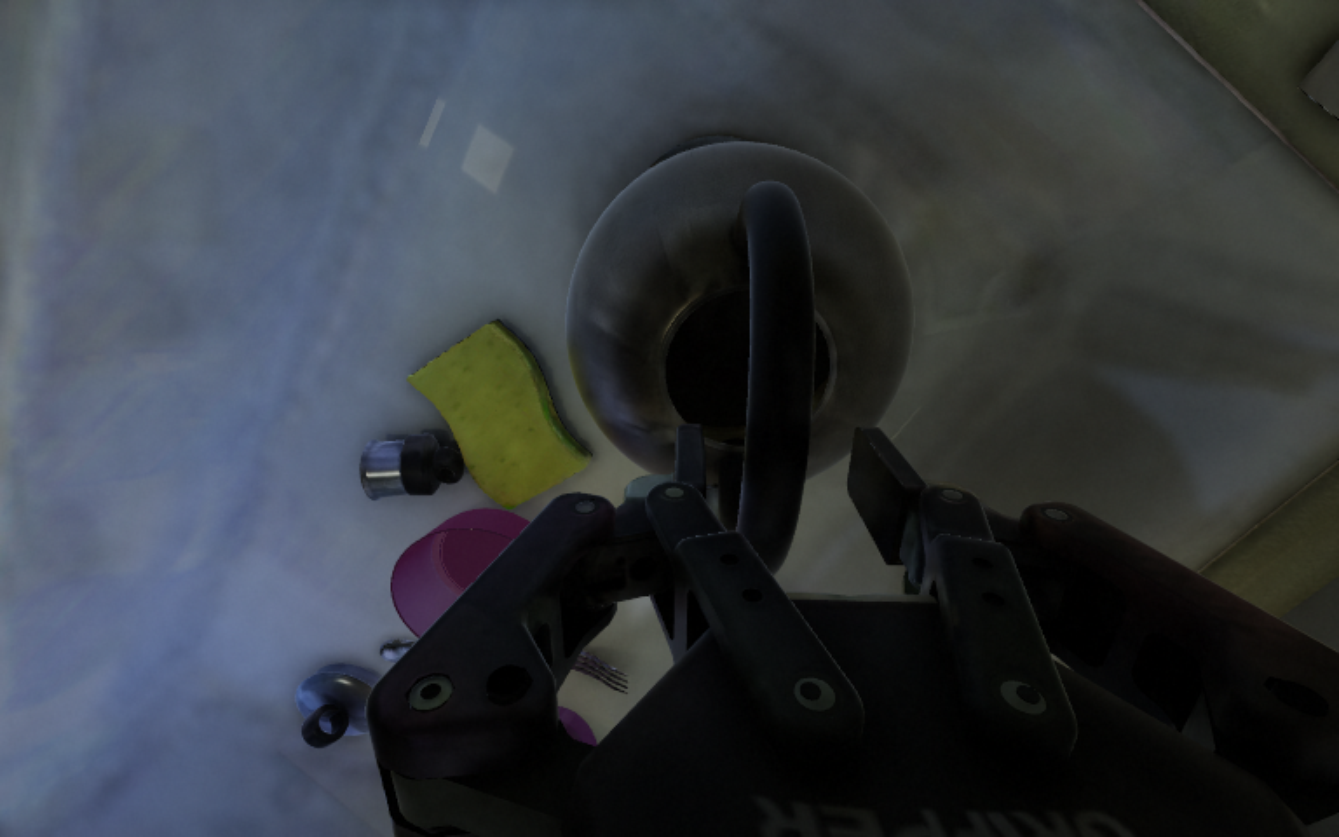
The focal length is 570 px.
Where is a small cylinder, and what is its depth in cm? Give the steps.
Position in the image: (417, 476)
Opposite edges: (409, 436), (414, 495)
Size in pixels = sqrt((414 - 409)**2 + (495 - 436)**2) = 59 px
Physical size ~ 4.0 cm
Distance = focal length * physical size / size in pixels = 570 * 4.0 / 59 = 38.6 cm
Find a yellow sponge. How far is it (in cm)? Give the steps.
Position in the image: (515, 443)
Opposite edges: (455, 345), (552, 488)
Size in pixels = sqrt((552 - 455)**2 + (488 - 345)**2) = 173 px
Physical size ~ 11.5 cm
Distance = focal length * physical size / size in pixels = 570 * 11.5 / 173 = 37.9 cm
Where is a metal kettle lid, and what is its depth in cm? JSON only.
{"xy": [332, 700], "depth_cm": 48.4}
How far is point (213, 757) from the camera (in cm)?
47.2
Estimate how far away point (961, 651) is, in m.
0.08
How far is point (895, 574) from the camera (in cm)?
37.4
